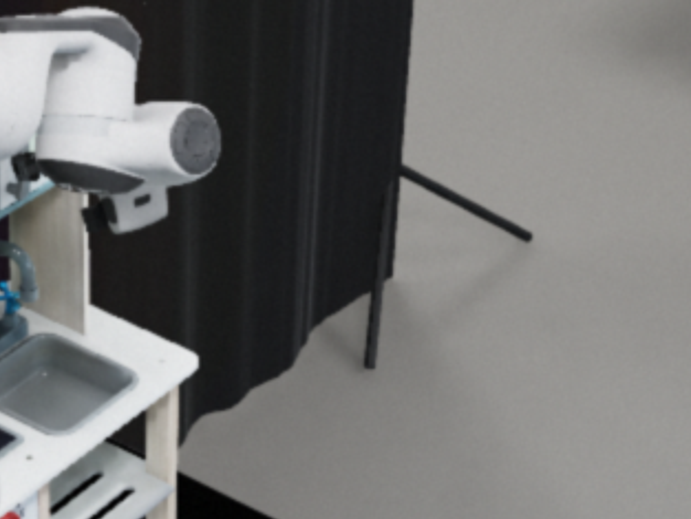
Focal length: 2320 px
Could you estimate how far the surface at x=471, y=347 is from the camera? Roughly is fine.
14 feet
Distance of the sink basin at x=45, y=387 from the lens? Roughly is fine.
10 feet
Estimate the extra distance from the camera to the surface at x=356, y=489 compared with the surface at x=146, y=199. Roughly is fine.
5 feet
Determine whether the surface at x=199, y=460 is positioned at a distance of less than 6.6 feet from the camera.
no
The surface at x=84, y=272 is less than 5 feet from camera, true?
no
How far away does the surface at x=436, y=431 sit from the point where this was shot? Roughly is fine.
14 feet
